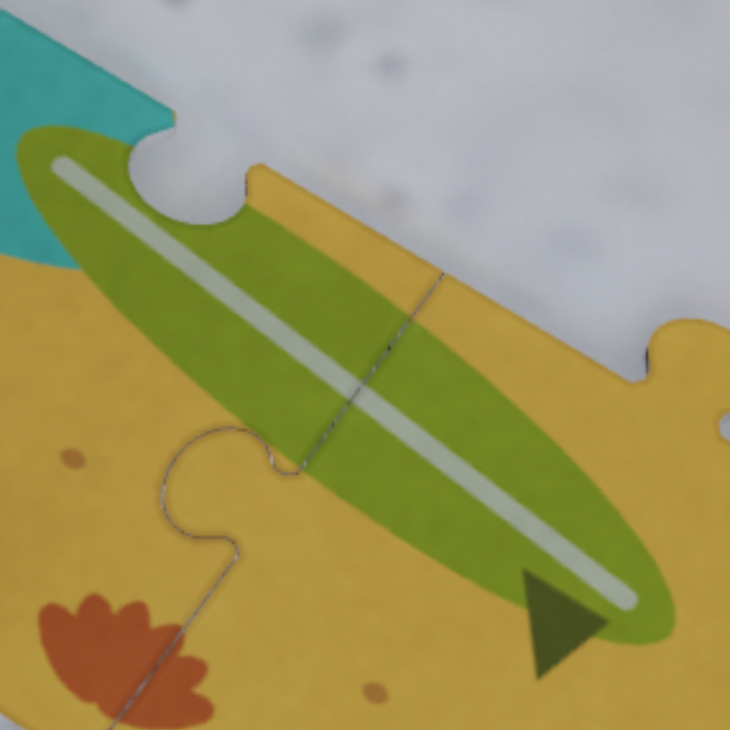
The range from the camera to the spot at pixel 565,550 is 0.31 m.
Relative to the camera, the spot at pixel 100,144 sits at a depth of 0.32 m.
The spot at pixel 39,700 appears at a camera distance of 0.30 m.
Between the spot at pixel 565,550 and the spot at pixel 373,246, the distance is 0.04 m.
Relative to the camera, the spot at pixel 259,506 sits at a depth of 0.31 m.
A string stretched from the spot at pixel 100,144 to the spot at pixel 580,440 would measure 0.05 m.
Looking through the camera, the spot at pixel 493,394 is about 0.31 m away.
